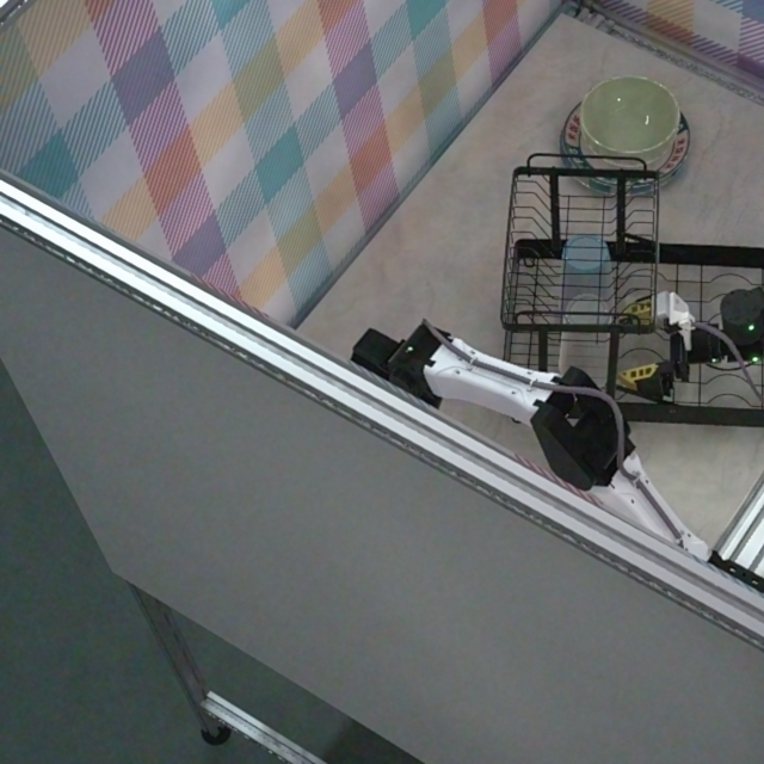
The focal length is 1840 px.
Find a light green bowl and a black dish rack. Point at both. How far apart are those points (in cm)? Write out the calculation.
Light green bowl: pixel (630, 110), depth: about 291.4 cm
Black dish rack: pixel (682, 416), depth: about 259.9 cm
Gap in the image plane: about 48.2 cm
Depth gap = 291.4 - 259.9 = 31.5 cm
Distance = sqrt(gap in the image plane^2 + depth gap^2) = sqrt(48.2^2 + 31.5^2) = 57.6 cm
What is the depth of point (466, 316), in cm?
274.4
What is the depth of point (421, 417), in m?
1.573
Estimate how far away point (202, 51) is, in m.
2.227
